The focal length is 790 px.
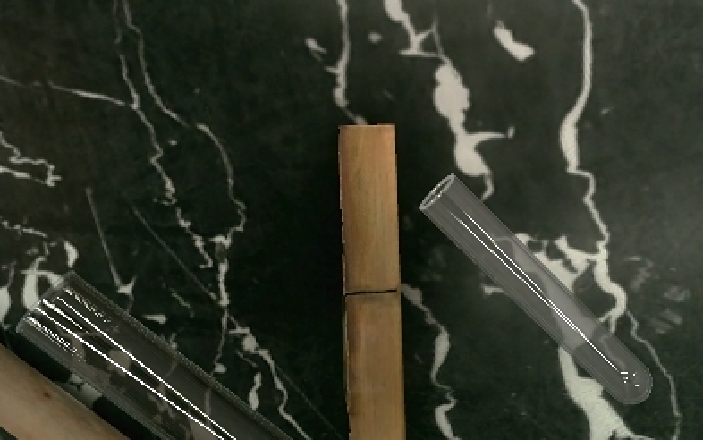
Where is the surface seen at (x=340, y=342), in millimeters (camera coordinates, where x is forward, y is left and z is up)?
(211, 2, -32)

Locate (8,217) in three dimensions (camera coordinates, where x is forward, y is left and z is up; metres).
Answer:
(0.210, 0.086, 0.001)

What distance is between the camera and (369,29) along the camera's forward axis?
0.625 feet

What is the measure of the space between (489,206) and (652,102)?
0.05 metres

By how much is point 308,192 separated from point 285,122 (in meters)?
0.02

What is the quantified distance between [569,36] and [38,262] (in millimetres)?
146

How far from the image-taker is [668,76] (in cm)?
18.6

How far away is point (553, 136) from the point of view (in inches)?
7.58

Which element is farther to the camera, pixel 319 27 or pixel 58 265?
pixel 58 265

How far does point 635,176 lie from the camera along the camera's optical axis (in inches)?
7.59

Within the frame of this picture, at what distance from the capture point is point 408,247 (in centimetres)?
20.3

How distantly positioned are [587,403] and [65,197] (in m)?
0.14

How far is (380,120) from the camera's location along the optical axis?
0.20 metres

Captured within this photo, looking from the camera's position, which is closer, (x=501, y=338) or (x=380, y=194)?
(x=380, y=194)

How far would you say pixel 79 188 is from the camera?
207mm

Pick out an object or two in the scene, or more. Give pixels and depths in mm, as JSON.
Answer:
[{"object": "clear test tube", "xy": [510, 265], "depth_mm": 189}, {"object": "light wooden bar", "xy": [362, 342], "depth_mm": 182}]

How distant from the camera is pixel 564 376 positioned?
207 mm
